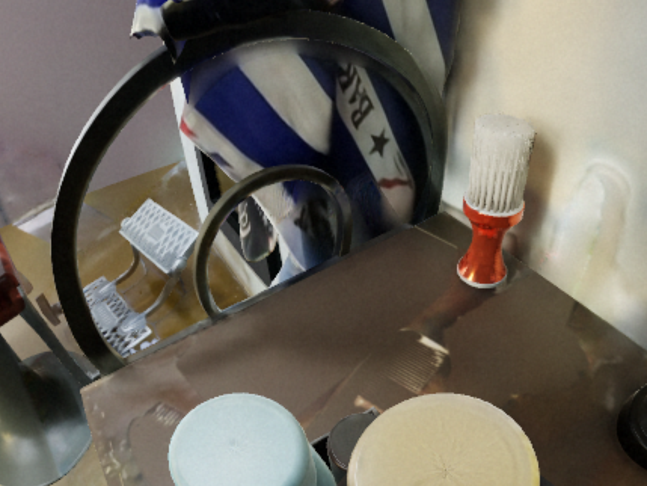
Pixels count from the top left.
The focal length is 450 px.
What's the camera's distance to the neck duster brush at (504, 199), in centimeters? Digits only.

33.9

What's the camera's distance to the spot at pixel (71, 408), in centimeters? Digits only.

122.6

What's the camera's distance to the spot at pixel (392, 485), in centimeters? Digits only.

7.6

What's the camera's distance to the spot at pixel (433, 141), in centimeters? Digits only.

44.3

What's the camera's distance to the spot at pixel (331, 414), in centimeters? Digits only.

30.8

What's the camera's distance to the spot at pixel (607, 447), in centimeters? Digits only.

25.1

